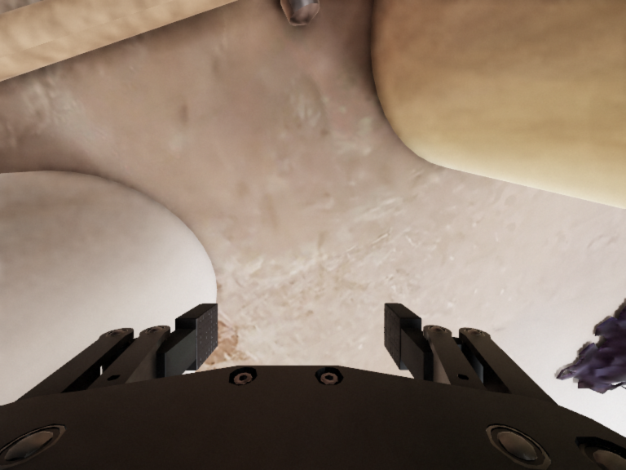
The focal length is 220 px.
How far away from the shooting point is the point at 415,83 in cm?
14.6

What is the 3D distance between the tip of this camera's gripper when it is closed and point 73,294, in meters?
0.107

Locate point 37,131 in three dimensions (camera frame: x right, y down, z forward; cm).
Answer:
(-22.3, -8.3, 17.9)

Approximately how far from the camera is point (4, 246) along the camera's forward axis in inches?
3.80

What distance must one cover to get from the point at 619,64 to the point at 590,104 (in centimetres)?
1.4

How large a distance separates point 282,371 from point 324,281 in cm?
23.5

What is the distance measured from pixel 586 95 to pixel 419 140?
0.125 meters

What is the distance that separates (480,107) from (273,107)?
6.07 inches

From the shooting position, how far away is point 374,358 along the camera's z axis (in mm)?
342

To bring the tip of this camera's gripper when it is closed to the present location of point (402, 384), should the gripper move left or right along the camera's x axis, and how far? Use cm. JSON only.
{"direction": "right", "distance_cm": 2.0}

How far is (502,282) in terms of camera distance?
1.046 ft

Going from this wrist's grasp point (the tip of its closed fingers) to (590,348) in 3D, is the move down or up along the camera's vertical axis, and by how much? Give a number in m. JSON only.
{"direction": "down", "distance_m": 0.171}

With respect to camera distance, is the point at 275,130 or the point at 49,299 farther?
the point at 275,130

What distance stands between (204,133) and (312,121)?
9.7cm

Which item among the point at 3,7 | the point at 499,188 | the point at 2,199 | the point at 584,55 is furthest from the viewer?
the point at 499,188

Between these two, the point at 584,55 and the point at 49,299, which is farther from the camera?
the point at 49,299

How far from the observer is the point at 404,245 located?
0.271 metres

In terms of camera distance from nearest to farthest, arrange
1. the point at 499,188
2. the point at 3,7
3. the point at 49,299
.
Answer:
the point at 49,299
the point at 3,7
the point at 499,188

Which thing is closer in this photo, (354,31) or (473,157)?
(473,157)

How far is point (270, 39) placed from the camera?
0.178 meters

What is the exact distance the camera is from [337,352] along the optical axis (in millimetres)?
325

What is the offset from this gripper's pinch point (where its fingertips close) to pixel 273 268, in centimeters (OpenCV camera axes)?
(-4.1, 0.1, 16.5)

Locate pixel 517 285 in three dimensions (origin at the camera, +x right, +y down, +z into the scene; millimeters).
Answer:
(300, 75, 326)

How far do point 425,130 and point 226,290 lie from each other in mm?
254

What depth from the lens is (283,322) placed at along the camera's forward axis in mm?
290

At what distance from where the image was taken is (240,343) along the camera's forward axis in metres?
0.293

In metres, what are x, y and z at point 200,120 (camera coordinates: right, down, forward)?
(-0.098, -0.099, 0.192)
